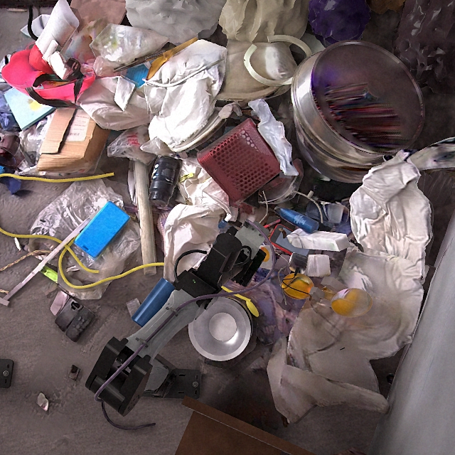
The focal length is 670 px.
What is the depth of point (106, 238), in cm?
168.7
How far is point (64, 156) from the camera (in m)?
1.658
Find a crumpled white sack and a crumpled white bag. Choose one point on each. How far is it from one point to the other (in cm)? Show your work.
Crumpled white sack: at (389, 263), depth ≈ 157.5 cm
Crumpled white bag: at (188, 118), depth ≈ 165.1 cm
Gap in the image plane ≈ 59.7 cm
Depth gap = 165.1 - 157.5 = 7.6 cm
Total distance = sqrt(gap in the image plane^2 + depth gap^2) = sqrt(59.7^2 + 7.6^2) = 60.2 cm
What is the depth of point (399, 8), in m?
1.612
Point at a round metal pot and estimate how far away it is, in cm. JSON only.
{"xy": [372, 87], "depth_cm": 147.3}
